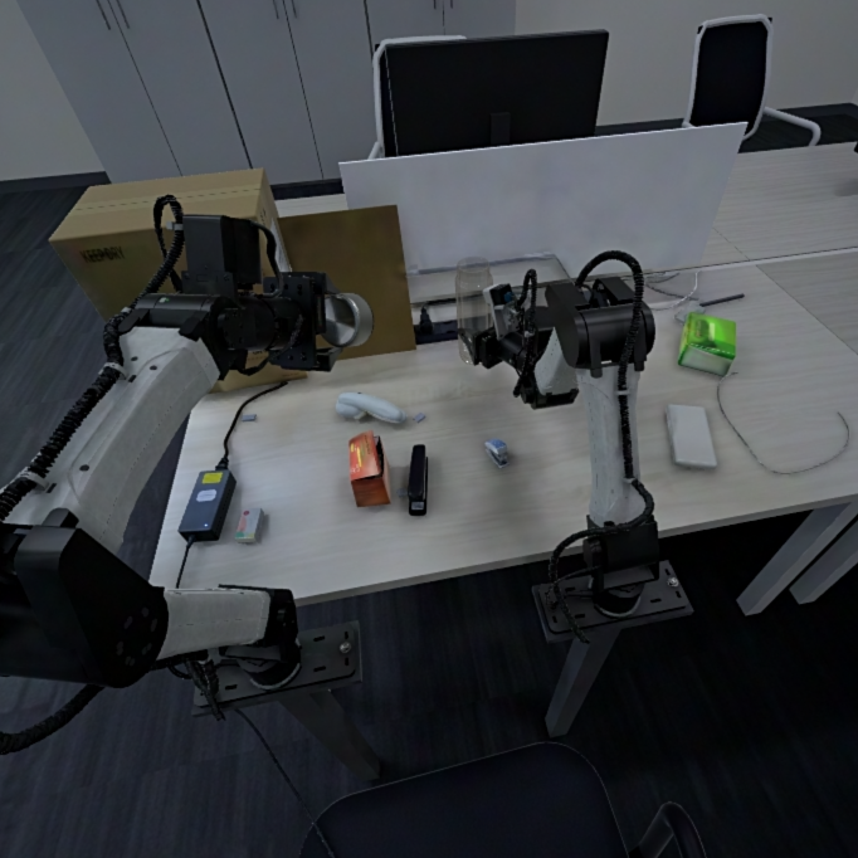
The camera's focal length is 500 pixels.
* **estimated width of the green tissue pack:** 11.2 centimeters.
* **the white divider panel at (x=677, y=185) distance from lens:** 101.8 centimeters.
